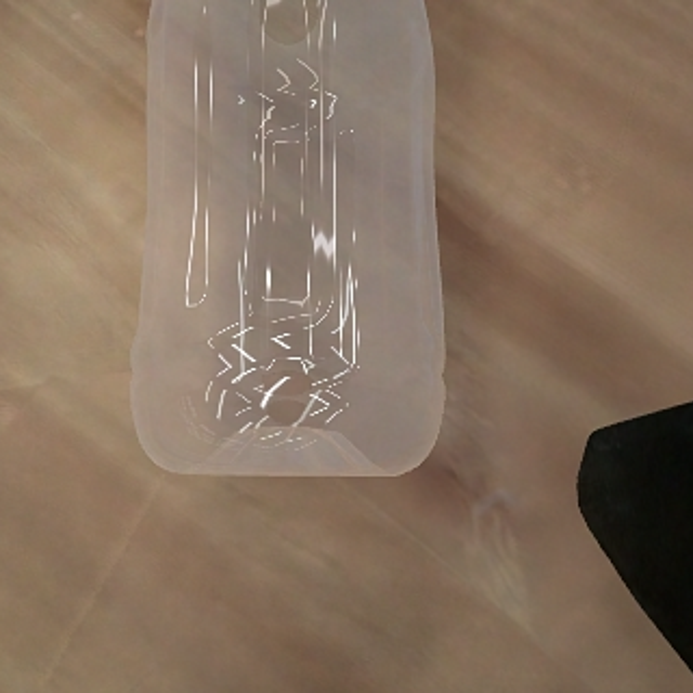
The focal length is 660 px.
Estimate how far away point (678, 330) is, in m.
0.160
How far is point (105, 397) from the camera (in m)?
0.163
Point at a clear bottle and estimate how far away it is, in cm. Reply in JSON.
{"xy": [291, 334], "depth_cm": 10.2}
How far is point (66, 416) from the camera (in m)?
0.162
